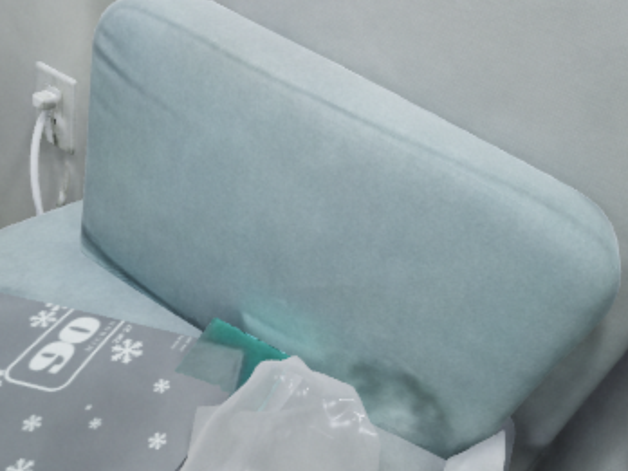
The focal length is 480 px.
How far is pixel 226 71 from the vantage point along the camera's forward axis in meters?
0.388

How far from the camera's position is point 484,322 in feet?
1.195

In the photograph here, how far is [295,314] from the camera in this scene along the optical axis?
452 millimetres

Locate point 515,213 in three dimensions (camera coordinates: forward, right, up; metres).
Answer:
(0.318, 0.146, 0.015)

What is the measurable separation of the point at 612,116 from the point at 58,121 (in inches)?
29.50

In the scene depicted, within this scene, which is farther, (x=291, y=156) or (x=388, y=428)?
(x=388, y=428)

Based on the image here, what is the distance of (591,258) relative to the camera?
0.304 metres

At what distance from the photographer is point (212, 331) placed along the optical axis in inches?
17.61

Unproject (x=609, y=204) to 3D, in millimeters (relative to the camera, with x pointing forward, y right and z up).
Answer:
(370, 260, 26)

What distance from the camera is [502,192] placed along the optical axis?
32.2cm

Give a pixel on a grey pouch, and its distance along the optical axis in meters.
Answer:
(9, 406), 0.415 meters

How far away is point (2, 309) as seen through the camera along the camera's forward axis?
0.472 metres

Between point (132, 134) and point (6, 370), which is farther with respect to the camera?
point (132, 134)

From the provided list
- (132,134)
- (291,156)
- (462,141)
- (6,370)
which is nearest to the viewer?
(462,141)

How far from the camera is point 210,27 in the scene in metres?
0.397

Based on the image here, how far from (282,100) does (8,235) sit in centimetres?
38.0

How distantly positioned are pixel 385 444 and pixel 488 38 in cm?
37.6

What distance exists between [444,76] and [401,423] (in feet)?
1.054
